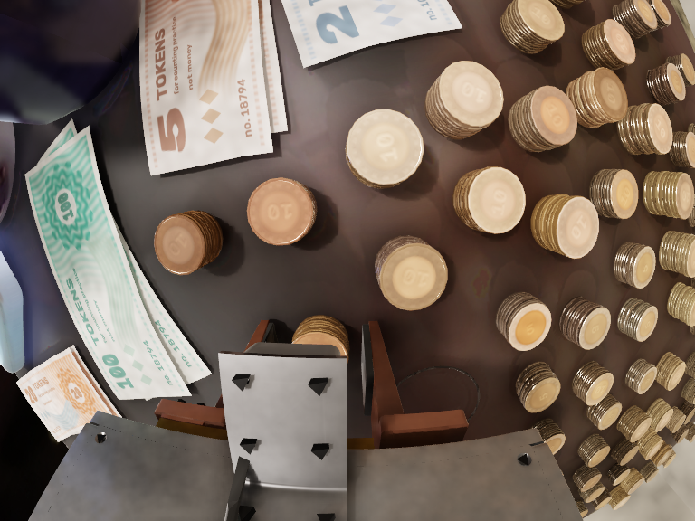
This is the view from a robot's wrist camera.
The green note seen at column 121, row 326 lies at a distance from the brown note seen at column 220, row 64 of about 15.1 centimetres.
The stacked coin seen at column 425, row 267 has a depth from the camera of 12.1 centimetres.
The brown note seen at column 220, row 64 is at a depth of 11.7 centimetres.
Measured point to point, the orange note seen at column 67, row 401 and the stacked coin seen at column 425, row 267 are 28.7 centimetres apart.
The photo places the spot at pixel column 515, row 207 at a depth of 11.6 centimetres.
As far as I can tell, the orange note seen at column 67, row 401 is 16.4 centimetres from the camera.
